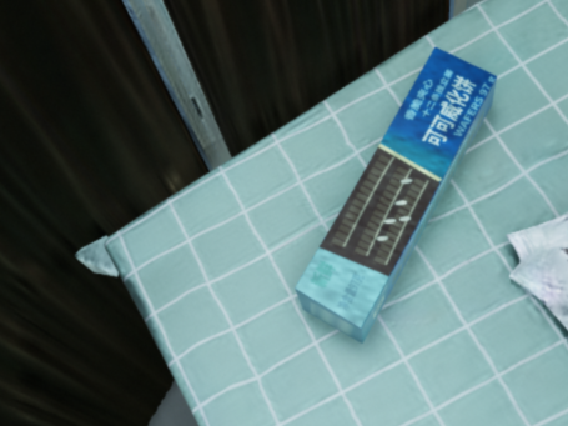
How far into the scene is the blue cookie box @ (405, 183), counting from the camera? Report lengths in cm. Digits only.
52.4
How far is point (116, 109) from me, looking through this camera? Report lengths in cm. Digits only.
85.4
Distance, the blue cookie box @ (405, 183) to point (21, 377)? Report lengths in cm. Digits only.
55.8
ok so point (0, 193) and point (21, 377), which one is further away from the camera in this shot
point (21, 377)
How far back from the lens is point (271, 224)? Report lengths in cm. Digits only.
57.5
